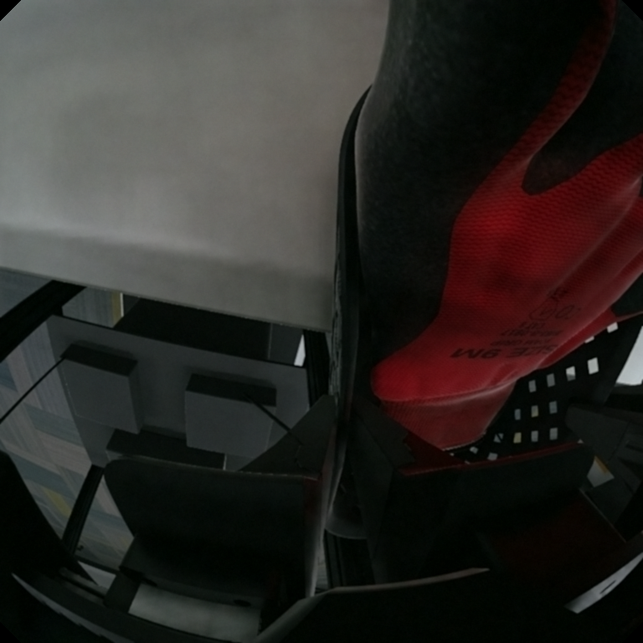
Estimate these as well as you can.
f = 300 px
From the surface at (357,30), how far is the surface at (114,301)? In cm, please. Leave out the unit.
109.5

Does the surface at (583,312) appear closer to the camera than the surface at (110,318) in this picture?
yes

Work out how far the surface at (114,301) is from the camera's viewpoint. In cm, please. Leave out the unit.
89.0

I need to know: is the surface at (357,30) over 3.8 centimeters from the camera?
yes

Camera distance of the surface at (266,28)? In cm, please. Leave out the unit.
8.2

